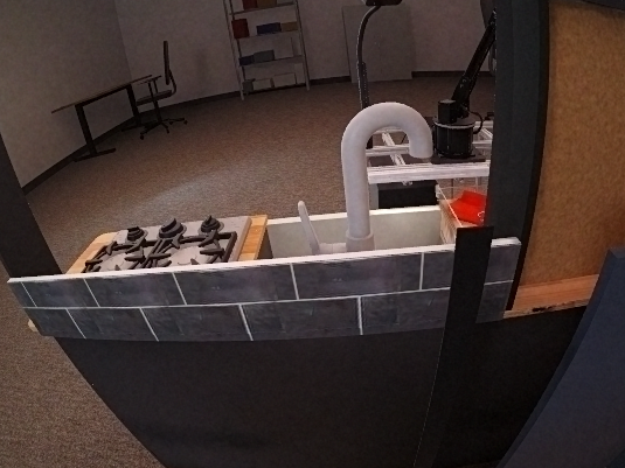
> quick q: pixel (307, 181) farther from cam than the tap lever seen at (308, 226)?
Yes
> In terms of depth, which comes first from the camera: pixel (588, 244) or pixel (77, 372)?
Pixel (588, 244)
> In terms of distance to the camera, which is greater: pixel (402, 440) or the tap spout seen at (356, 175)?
Pixel (402, 440)
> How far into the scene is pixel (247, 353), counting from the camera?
18.1 in
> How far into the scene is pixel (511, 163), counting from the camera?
13.2 in
